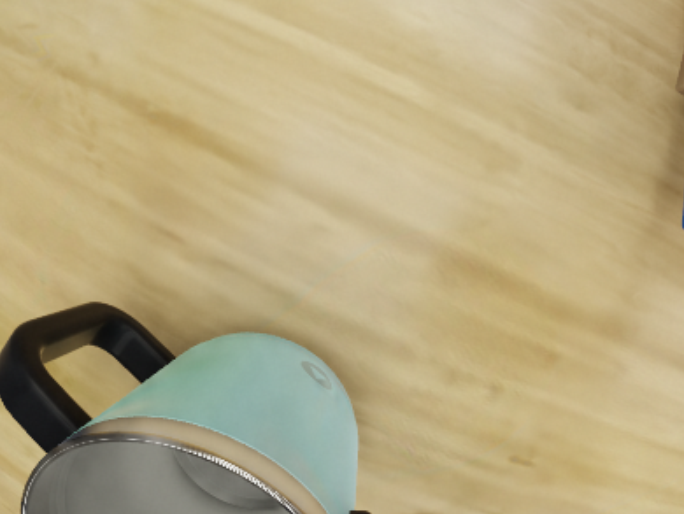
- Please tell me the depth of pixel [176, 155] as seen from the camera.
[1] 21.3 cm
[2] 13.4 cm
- 1
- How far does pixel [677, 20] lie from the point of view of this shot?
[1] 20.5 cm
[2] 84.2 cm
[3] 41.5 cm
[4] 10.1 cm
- 1
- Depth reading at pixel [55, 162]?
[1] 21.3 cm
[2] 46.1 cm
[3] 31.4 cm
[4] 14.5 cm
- 1
